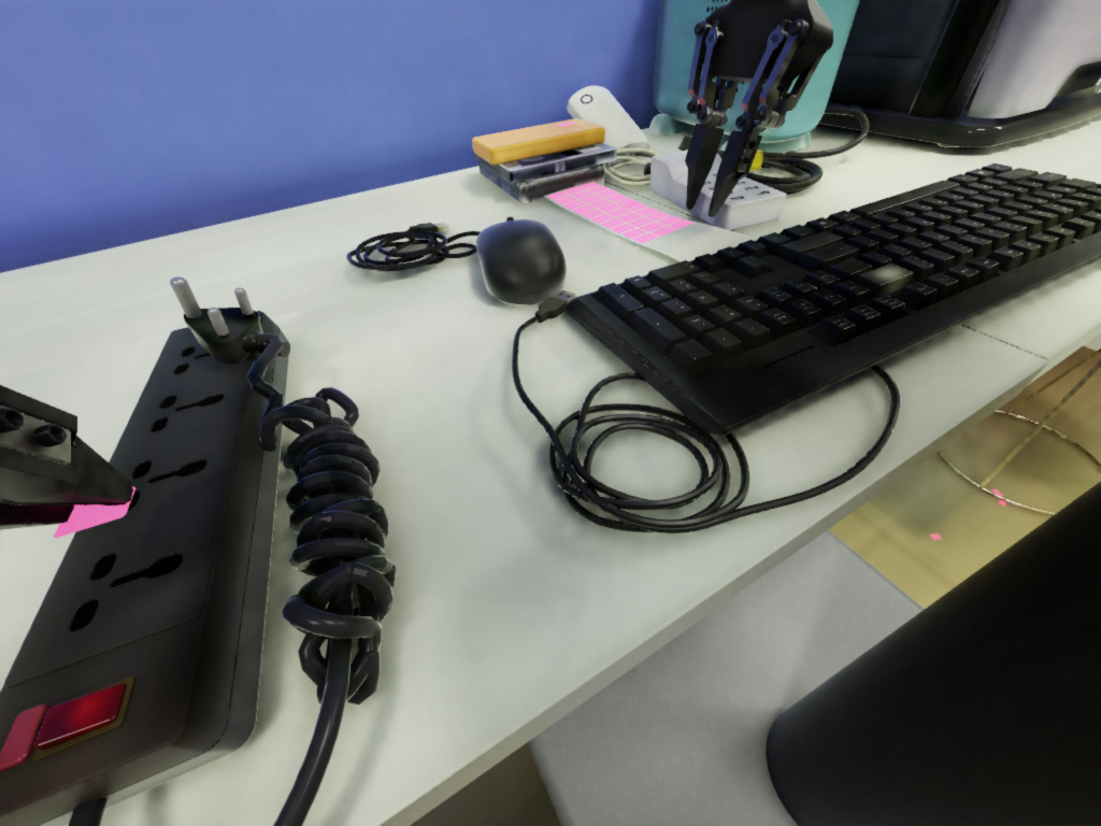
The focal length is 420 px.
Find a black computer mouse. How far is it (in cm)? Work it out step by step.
Location: (532, 276)
Endpoints: (481, 270), (562, 250)
Span in the image = sqrt((562 - 481)^2 + (270 - 250)^2) = 83 px
Physical span ≈ 6.0 cm
Depth = focal length * physical span / span in the image = 420 * 6.0 / 83 = 30.4 cm
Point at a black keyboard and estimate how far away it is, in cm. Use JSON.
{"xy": [747, 297], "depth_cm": 24.8}
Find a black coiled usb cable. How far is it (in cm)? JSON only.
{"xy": [430, 239], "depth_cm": 36.8}
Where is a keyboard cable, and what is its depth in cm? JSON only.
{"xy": [614, 508], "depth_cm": 16.3}
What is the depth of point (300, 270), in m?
0.373
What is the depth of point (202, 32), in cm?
39.9
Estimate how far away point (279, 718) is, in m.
0.133
